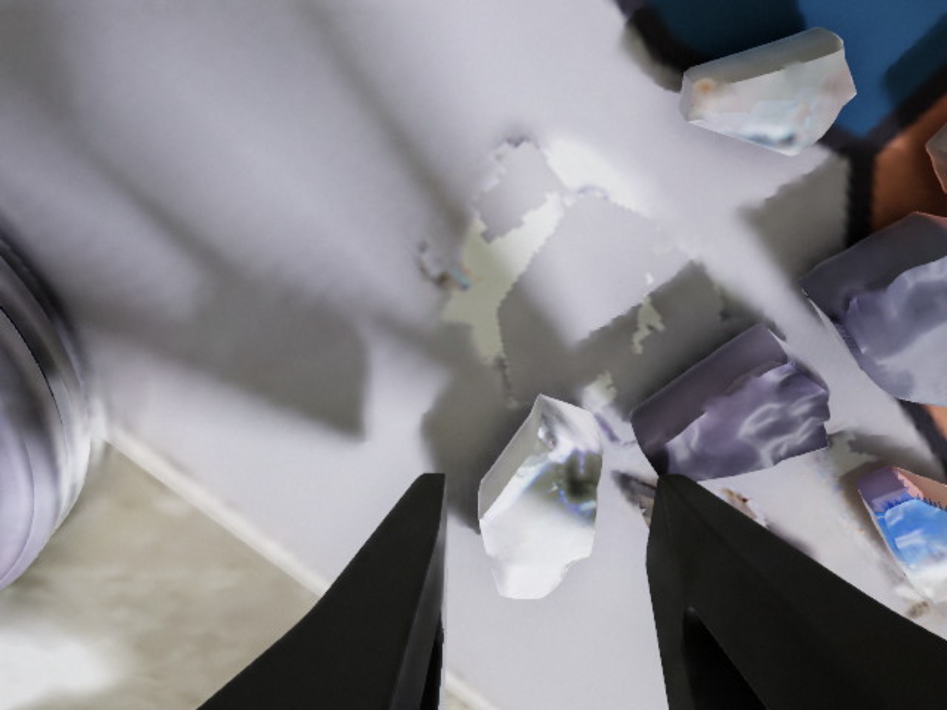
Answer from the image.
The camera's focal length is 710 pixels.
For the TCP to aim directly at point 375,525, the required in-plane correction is 2 cm left and 1 cm down.
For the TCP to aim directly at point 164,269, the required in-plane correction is 4 cm left and 3 cm up.
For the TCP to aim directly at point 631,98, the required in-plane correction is 1 cm right and 5 cm up.
